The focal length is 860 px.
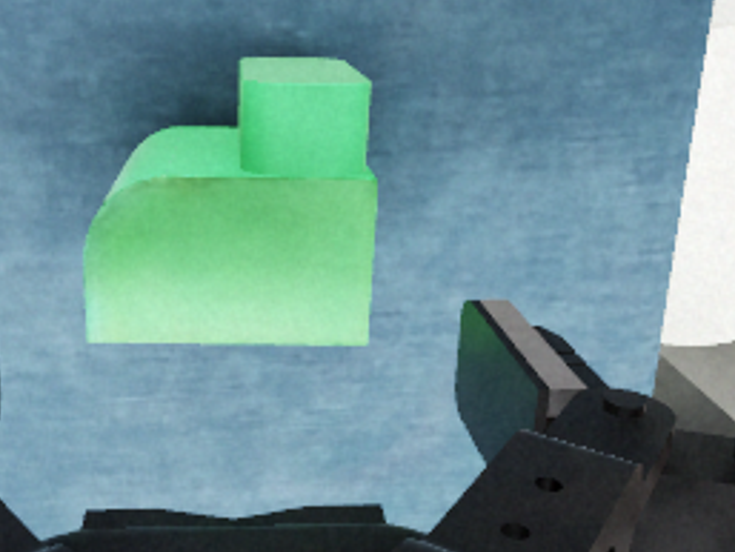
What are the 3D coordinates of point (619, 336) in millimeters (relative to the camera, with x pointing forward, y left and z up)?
(271, -73, -18)

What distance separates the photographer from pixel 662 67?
24.6 cm

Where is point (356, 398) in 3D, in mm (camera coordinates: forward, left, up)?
(266, 5, -37)

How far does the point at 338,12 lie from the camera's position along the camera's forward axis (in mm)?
227

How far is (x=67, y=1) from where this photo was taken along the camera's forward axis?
0.215 metres

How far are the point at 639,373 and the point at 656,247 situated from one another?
40 mm

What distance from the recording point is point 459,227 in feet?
0.827

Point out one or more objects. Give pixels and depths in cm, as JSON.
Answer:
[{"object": "green block", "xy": [235, 255], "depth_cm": 18.0}]

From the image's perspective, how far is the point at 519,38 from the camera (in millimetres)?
237

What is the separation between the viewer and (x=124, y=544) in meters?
0.081

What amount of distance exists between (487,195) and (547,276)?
0.102 feet

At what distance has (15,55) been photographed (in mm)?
218

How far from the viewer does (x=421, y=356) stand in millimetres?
264
